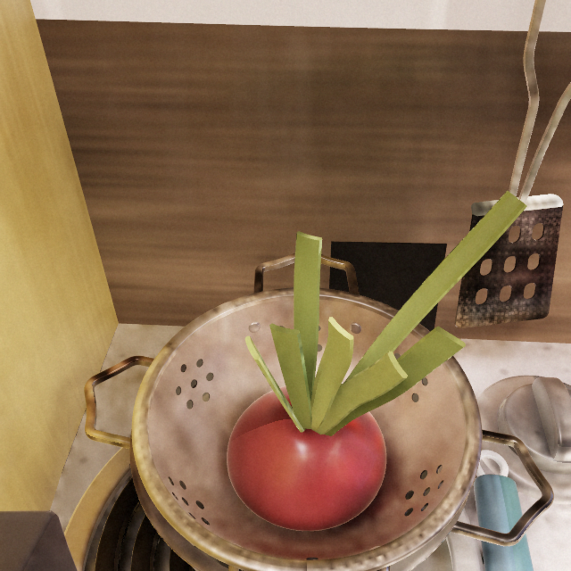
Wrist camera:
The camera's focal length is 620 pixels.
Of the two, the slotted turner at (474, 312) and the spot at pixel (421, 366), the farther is the slotted turner at (474, 312).
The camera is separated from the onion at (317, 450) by 17.6 cm.
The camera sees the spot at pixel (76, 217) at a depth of 23.1 cm.
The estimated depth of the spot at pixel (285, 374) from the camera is 14.7 cm.
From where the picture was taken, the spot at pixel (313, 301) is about 15.1 cm away.
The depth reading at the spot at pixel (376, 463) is 18.4 cm.
